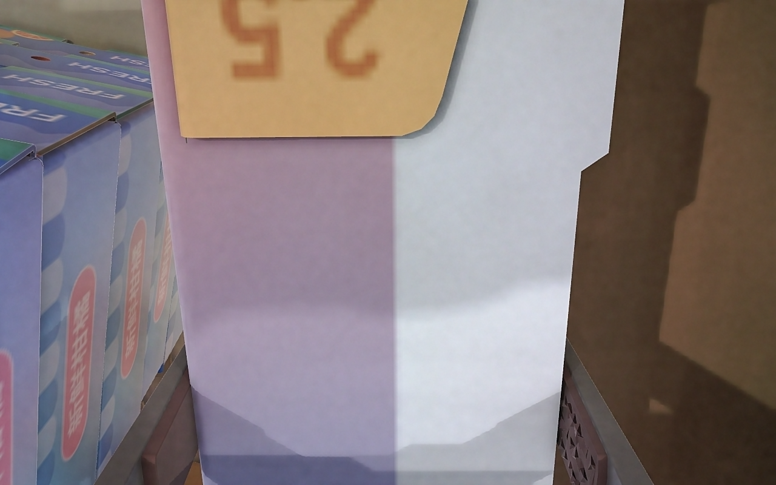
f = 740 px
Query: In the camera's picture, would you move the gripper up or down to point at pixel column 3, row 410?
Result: down
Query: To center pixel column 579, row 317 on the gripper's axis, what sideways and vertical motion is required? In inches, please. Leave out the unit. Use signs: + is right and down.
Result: (2.8, 0.5)
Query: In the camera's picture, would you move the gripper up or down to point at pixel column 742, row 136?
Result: up
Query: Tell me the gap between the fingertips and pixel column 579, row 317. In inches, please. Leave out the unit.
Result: 3.8
